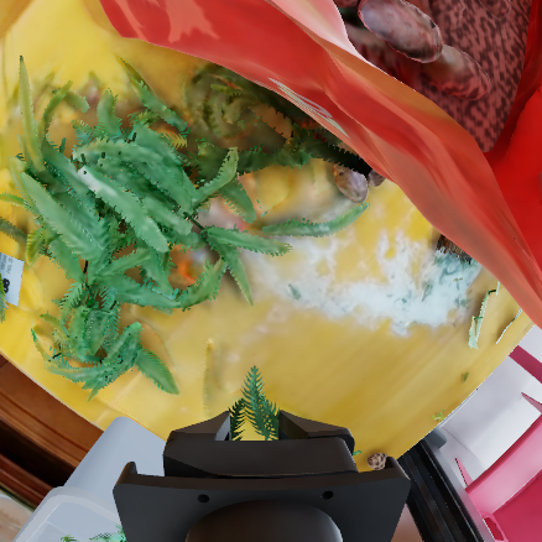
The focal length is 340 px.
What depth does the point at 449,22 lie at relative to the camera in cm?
11.2

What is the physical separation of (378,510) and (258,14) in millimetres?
169

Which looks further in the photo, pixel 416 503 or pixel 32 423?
pixel 416 503

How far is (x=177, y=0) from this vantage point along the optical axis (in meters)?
0.101

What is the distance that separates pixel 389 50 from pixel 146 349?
0.876ft

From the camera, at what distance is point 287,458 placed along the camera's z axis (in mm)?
107

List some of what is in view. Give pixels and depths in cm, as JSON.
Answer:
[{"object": "white paper label", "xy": [11, 286], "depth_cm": 23.7}, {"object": "bushy green branch", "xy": [129, 357], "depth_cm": 24.8}]

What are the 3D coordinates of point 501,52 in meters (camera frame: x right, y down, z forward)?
(0.121, -0.114, 0.121)

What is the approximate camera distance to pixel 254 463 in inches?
4.15

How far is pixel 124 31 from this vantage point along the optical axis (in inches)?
6.50

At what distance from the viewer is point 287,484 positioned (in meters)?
0.092

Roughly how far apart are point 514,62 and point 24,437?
2.349 ft

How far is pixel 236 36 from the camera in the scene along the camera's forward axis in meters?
0.100

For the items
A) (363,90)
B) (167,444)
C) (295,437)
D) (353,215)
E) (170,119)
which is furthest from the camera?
(353,215)

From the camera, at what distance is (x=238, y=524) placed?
78 millimetres

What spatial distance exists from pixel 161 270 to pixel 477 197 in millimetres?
195

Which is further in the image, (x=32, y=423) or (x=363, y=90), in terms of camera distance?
(x=32, y=423)

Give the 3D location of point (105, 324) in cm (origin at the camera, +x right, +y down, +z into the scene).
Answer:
(-12.9, 4.1, 24.0)
